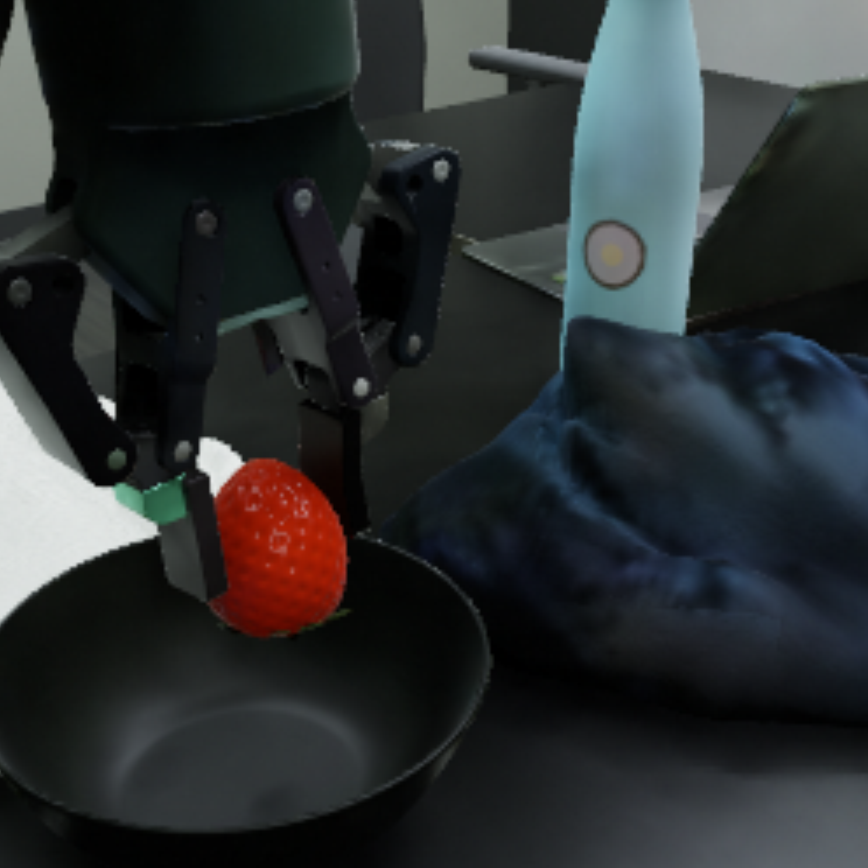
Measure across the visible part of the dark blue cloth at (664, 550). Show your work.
Actual size ≈ 14.9 cm
Edges: (630, 695), (718, 332)
Size in pixels = √((718 - 630)² + (695 - 332)²) = 374 px
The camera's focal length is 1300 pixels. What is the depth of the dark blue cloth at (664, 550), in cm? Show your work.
Depth = focal length · actual size / size in pixels = 1300 · 14.9 / 374 = 51.8 cm
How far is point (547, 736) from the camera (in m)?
0.49
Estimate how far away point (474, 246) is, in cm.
97.5
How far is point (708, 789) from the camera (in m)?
0.47
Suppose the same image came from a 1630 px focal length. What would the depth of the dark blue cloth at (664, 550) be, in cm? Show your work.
Depth = focal length · actual size / size in pixels = 1630 · 14.9 / 374 = 64.9 cm
